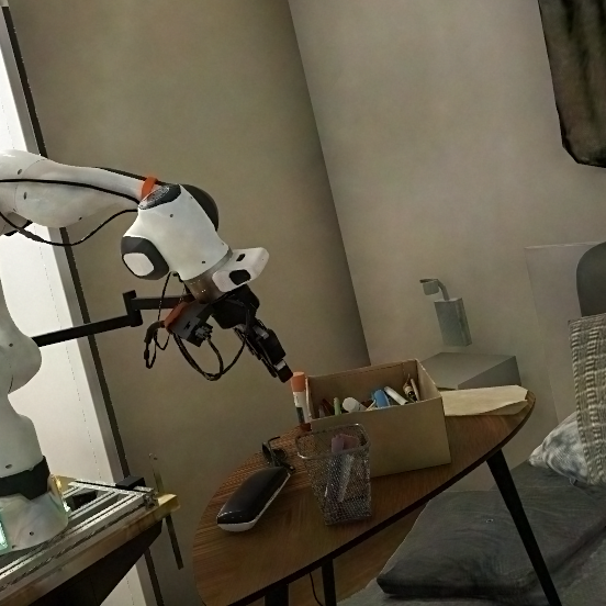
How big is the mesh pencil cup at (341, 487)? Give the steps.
Actual size ≈ 13.4 cm
Edges: (329, 427), (349, 522)
Size in pixels = √((349 − 329)² + (522 − 427)²) = 97 px
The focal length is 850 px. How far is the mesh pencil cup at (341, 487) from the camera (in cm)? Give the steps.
Depth = focal length × actual size ÷ size in pixels = 850 × 13.4 ÷ 97 = 117.4 cm
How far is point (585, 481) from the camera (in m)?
2.033
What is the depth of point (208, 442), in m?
2.858
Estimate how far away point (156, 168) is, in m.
2.805
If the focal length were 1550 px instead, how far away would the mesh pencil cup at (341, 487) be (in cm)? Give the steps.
Depth = focal length × actual size ÷ size in pixels = 1550 × 13.4 ÷ 97 = 214.1 cm
